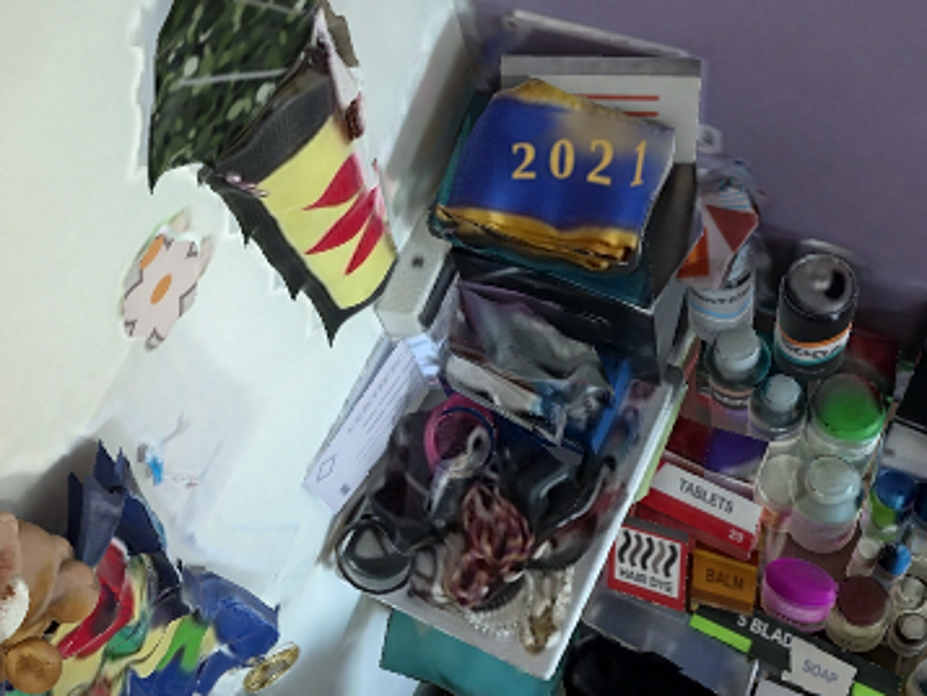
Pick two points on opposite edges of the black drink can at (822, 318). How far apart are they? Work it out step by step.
Physical size: about 6.0 cm
Endpoints: (779, 308), (851, 326)
Apparent size = sqrt((851 - 779)^2 + (326 - 308)^2) = 74 px
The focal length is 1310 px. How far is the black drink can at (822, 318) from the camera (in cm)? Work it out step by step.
Distance = focal length * physical size / apparent size = 1310 * 6.0 / 74 = 106.2 cm
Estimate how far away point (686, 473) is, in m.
1.186
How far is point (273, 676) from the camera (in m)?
1.059
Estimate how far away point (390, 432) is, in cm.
117.3
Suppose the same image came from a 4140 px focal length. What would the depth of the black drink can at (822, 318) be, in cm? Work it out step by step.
Distance = focal length * physical size / apparent size = 4140 * 6.0 / 74 = 335.7 cm
